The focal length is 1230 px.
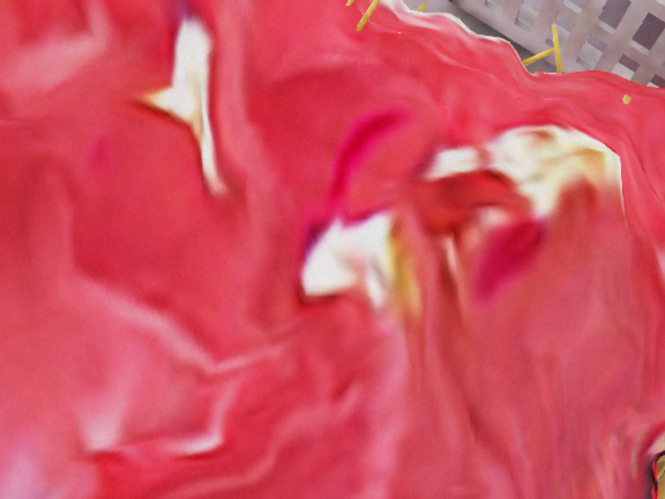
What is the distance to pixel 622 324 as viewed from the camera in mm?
447

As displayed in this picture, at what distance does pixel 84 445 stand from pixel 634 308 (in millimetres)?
204

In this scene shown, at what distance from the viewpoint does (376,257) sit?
1.485ft

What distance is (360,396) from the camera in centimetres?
44.3

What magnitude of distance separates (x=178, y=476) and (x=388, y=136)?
0.470 ft

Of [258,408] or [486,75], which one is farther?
[486,75]

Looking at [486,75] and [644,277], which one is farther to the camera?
[486,75]

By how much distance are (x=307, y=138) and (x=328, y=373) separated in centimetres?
8.9

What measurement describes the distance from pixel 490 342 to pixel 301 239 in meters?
0.078

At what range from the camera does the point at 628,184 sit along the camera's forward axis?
1.435 feet

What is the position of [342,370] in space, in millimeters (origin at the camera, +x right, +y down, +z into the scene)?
(4, 44, 443)

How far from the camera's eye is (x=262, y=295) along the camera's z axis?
43.8 centimetres

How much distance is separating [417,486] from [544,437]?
4.9 cm

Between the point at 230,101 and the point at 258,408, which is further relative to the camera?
the point at 230,101

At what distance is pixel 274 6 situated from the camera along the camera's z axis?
0.471 meters

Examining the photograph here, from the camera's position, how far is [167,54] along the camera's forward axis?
18.30 inches

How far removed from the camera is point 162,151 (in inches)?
18.19

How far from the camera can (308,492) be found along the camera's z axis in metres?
0.436

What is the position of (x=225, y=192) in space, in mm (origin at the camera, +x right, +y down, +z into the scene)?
(-40, -21, 458)

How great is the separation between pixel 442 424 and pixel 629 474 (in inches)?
2.71

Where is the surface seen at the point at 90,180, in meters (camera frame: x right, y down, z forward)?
(-0.090, -0.026, 0.460)
